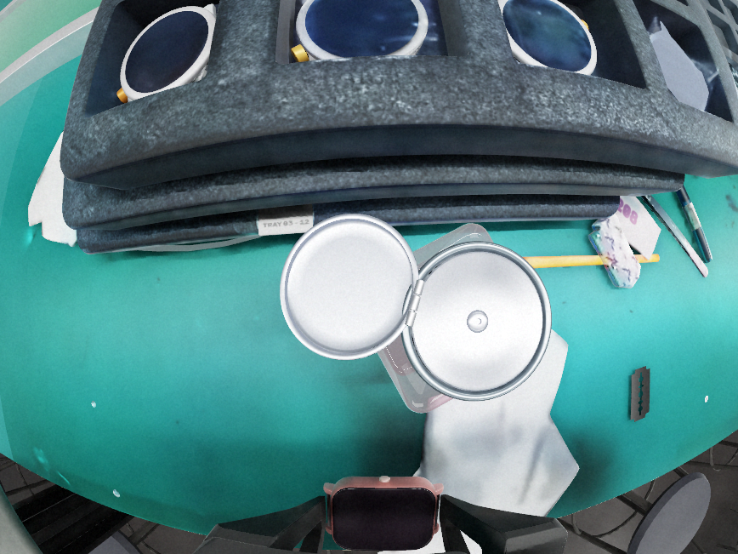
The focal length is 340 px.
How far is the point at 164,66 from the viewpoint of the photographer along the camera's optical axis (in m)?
0.10

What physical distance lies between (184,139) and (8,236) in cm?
35.5

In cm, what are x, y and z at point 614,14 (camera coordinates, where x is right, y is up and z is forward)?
(11.3, 12.0, 9.2)

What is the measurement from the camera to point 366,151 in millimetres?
120

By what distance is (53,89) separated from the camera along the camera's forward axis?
0.23m

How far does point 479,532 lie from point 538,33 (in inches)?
7.31

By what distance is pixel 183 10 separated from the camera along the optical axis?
0.333ft

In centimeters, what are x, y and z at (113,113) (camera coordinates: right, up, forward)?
(-9.7, 6.1, 9.1)

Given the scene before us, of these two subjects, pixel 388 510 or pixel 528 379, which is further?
pixel 528 379

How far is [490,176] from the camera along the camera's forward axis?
130 mm

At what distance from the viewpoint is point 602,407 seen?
7.58 inches

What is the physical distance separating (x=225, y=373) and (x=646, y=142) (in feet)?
0.83

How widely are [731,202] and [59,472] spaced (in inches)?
29.42

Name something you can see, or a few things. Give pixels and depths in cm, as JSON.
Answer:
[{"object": "dark pen", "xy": [700, 241], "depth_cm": 19.4}, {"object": "white patterned block", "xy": [604, 231], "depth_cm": 19.4}, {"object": "pink watch case", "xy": [406, 522], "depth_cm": 12.1}]

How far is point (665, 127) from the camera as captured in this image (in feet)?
0.30

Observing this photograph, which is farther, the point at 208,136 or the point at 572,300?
the point at 572,300

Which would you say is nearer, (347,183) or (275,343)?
(347,183)

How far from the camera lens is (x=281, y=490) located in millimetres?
191
